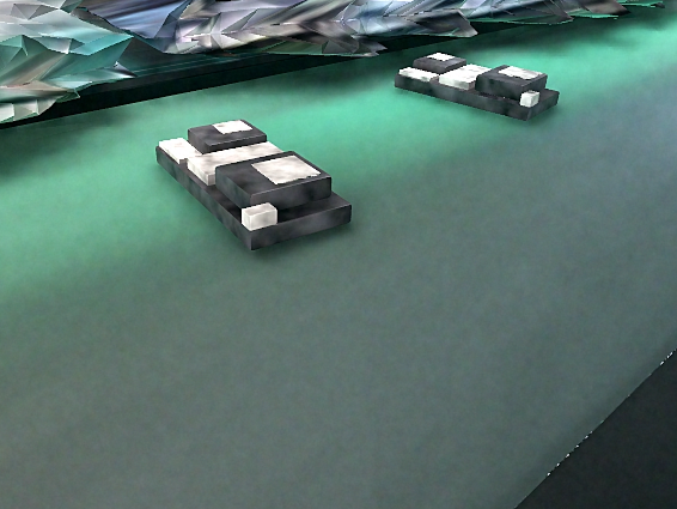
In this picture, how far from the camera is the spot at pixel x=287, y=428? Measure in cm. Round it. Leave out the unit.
14
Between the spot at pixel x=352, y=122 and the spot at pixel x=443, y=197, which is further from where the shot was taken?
spot at pixel x=352, y=122
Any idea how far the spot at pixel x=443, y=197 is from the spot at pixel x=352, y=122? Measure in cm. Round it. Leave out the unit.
9
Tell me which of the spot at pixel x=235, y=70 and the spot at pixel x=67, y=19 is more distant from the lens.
spot at pixel x=235, y=70
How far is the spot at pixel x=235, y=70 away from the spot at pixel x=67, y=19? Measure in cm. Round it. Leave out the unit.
9
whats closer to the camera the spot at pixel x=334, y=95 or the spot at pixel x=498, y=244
spot at pixel x=498, y=244
